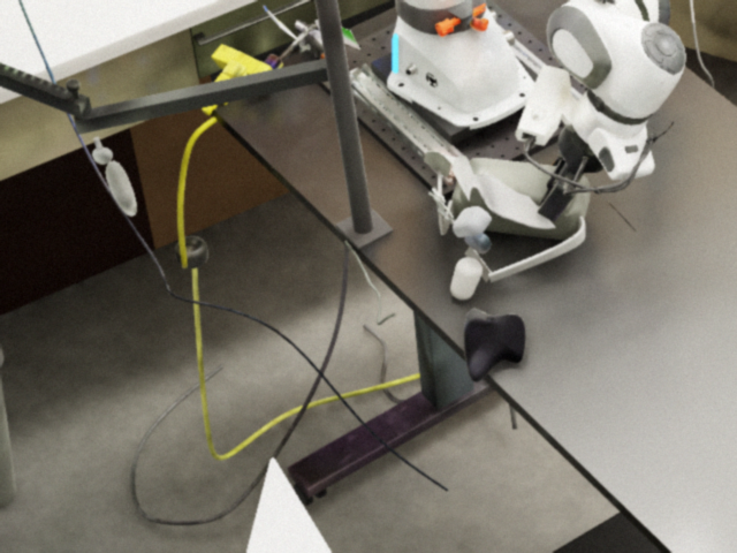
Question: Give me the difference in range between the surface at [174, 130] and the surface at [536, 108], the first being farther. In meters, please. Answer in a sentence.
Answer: The additional distance from the camera to the surface at [174, 130], beyond the surface at [536, 108], is 1.24 m.

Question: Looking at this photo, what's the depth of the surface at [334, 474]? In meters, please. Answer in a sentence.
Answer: The surface at [334, 474] appears at a camera distance of 4.12 m.

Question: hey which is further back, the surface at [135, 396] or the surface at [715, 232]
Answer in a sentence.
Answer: Between the surface at [135, 396] and the surface at [715, 232], the more distant from the lens is the surface at [135, 396].

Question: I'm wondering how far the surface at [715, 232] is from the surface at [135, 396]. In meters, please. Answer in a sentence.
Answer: Measured point to point, the surface at [135, 396] and the surface at [715, 232] are 1.35 m apart.

